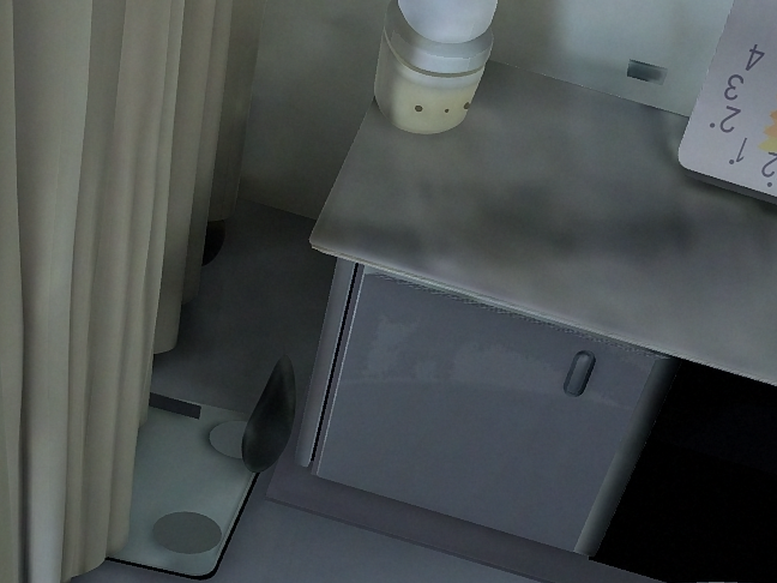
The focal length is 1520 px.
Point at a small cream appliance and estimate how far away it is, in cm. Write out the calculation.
Location: (411, 73)
Endpoints: (378, 54), (483, 70)
Apparent size = sqrt((483 - 378)^2 + (70 - 54)^2) = 106 px
Real size ≈ 10.7 cm
Depth = focal length * real size / apparent size = 1520 * 10.7 / 106 = 153.4 cm
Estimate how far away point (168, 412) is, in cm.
168.6
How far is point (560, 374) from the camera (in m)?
1.50
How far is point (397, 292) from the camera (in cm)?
147.0
